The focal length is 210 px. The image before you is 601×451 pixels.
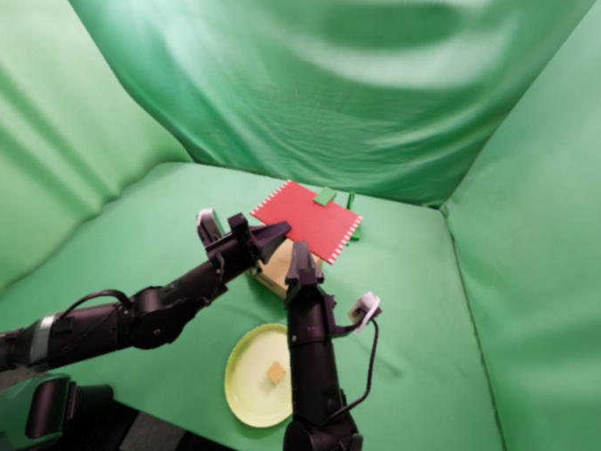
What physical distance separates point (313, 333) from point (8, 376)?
71.91 inches

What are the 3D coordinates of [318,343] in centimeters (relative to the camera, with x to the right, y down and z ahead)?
(2.4, 13.8, 24.9)

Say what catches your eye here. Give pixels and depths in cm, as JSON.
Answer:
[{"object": "red rectangular board", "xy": [311, 222], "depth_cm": 38.2}]

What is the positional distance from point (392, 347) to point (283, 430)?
0.294m

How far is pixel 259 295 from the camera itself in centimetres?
59.8

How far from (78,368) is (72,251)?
0.364 meters

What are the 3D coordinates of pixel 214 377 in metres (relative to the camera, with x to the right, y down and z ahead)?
(-0.188, 0.342, 0.497)

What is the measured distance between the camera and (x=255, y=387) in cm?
48.0

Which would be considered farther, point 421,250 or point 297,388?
point 421,250

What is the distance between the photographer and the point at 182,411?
0.466 metres

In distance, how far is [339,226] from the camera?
37.6cm

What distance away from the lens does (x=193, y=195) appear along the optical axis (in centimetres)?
82.9

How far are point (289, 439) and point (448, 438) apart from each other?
432 millimetres

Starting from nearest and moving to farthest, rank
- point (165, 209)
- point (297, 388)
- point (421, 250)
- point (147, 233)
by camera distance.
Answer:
point (297, 388)
point (421, 250)
point (147, 233)
point (165, 209)

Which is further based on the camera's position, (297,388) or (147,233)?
(147,233)

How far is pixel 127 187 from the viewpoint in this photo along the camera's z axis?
86.5 cm

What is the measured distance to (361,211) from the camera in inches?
30.11

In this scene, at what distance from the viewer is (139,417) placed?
3.444 ft
